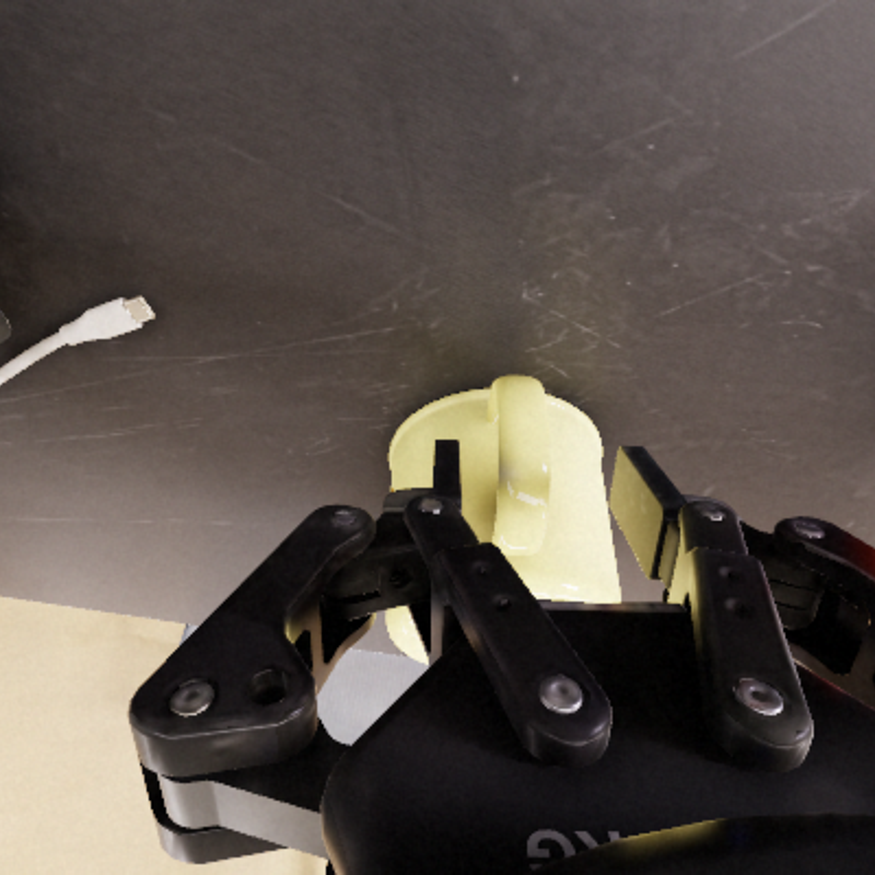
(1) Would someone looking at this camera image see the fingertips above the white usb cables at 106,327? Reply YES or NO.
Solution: NO.
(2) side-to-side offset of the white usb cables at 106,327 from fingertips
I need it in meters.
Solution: 0.14 meters to the left to line up with the white usb cables at 106,327.
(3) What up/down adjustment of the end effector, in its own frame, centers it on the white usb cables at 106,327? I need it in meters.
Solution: The up/down move of the end effector in its own frame that lines it up with the white usb cables at 106,327 is 0.03 meters up.
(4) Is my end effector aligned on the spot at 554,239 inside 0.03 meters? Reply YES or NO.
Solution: NO
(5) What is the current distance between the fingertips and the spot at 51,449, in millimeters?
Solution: I estimate 225 millimeters.
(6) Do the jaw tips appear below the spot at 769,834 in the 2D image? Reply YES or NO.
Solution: NO.
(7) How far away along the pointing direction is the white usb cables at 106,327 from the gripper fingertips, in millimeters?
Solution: 38 millimeters more.
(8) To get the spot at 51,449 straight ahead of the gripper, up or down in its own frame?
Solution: In the end effector's frame, the vertical direction toward the spot at 51,449 is down.
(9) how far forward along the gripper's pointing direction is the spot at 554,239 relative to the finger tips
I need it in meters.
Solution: 0.03 meters more.
